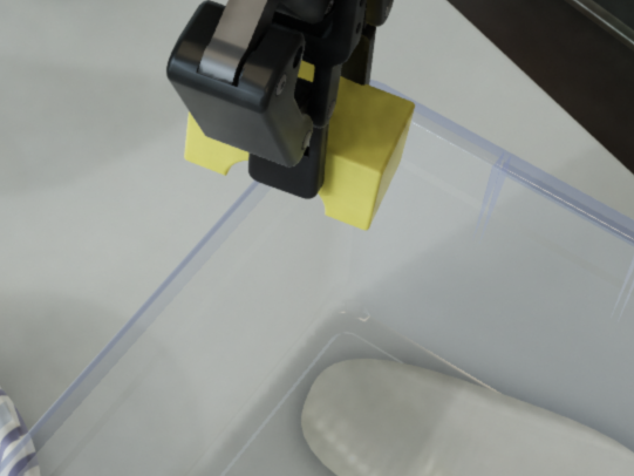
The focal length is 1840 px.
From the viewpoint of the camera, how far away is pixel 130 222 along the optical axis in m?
0.80

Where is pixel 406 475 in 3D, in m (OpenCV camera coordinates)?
(0.035, 0.094, 0.727)

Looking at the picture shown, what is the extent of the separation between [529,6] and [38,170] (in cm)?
58.4

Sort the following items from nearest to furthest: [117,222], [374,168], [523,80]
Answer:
[374,168]
[117,222]
[523,80]

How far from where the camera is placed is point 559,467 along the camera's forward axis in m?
0.73

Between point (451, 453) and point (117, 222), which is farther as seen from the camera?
point (117, 222)

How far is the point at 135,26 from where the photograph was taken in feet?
2.83

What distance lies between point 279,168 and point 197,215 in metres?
0.28

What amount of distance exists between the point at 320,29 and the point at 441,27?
397 millimetres

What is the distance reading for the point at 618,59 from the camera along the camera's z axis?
128.9 centimetres

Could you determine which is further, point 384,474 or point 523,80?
point 523,80

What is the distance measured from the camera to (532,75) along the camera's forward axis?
1272 mm

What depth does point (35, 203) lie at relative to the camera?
801 millimetres

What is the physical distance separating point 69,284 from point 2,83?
0.12m

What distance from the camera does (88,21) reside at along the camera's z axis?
2.830ft

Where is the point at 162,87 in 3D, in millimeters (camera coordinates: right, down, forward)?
(-71, -69, 842)

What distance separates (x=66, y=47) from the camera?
2.798 ft
